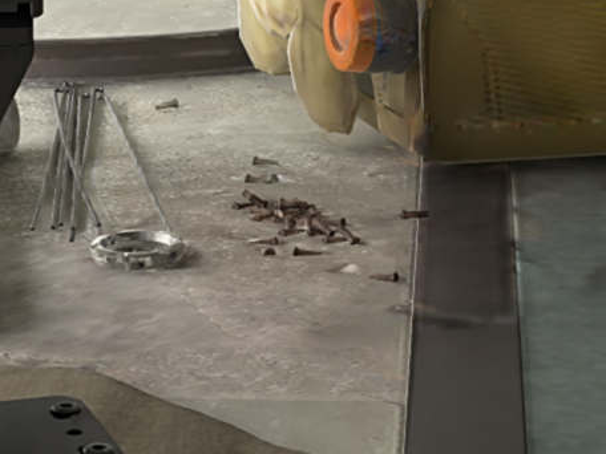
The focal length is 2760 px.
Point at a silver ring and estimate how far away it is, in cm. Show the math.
Pixel: (128, 256)
Edge pixels: (90, 250), (185, 250)
Apparent size = 185 − 90 = 95 px
Real size ≈ 3.9 cm
Distance from the camera = focal length × real size ÷ apparent size = 2760 × 3.9 ÷ 95 = 113.3 cm
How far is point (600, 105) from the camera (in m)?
1.27
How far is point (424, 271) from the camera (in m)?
1.11
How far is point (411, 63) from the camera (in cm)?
124.7
